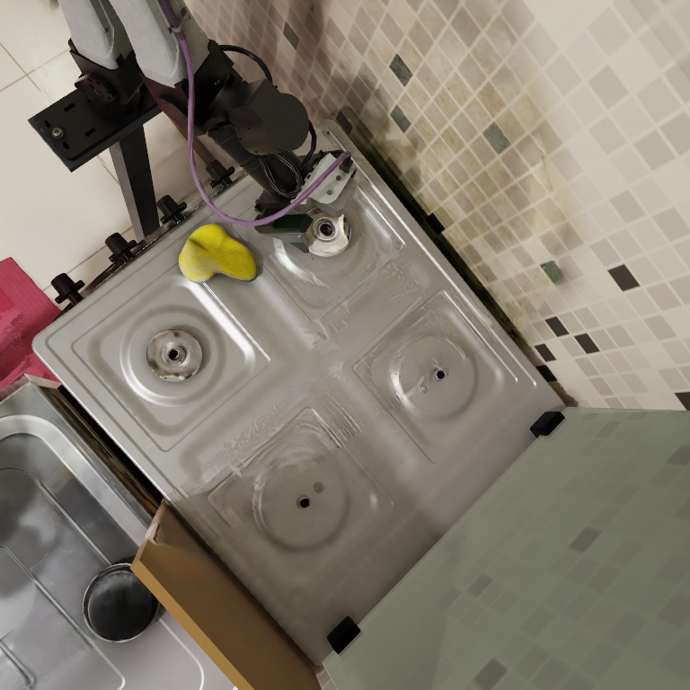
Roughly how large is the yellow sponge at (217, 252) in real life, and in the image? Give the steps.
Physical size ≈ 9.2 cm
Edge pixels: (179, 254), (251, 252)
Size in pixels = √((251 - 179)² + (254 - 252)²) = 72 px
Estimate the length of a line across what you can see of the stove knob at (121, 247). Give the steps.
Physical size ≈ 3.3 cm
Edge pixels: (107, 247), (133, 247)
Size in pixels = 133 - 107 = 26 px
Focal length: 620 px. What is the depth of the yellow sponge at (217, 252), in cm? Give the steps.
Depth = focal length · physical size / size in pixels = 620 · 9.2 / 72 = 79.2 cm
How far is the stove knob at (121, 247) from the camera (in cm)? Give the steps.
Depth = focal length · physical size / size in pixels = 620 · 3.3 / 26 = 78.7 cm
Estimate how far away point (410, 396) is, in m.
0.880
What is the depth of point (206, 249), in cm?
81.9
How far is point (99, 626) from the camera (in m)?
0.737
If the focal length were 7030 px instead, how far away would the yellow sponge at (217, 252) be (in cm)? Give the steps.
Depth = focal length · physical size / size in pixels = 7030 · 9.2 / 72 = 898.3 cm
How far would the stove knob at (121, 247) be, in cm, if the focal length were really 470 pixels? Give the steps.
Depth = focal length · physical size / size in pixels = 470 · 3.3 / 26 = 59.7 cm
